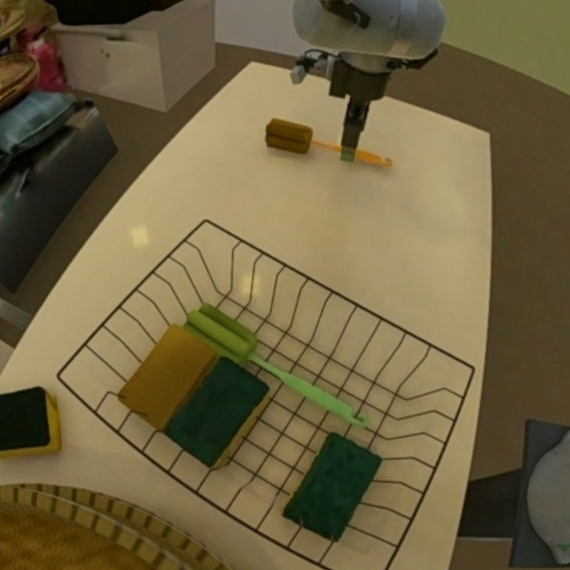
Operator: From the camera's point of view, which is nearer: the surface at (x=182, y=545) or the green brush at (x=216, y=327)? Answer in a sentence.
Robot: The surface at (x=182, y=545) is closer to the camera.
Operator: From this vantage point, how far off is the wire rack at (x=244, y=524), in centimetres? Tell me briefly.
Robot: Close to 30.6 cm.
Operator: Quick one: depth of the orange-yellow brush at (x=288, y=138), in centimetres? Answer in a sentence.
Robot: I'd estimate 66.2 cm.
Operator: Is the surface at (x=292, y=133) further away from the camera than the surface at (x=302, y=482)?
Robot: Yep.
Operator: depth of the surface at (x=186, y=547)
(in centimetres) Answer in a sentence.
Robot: It's roughly 28.8 cm from the lens.
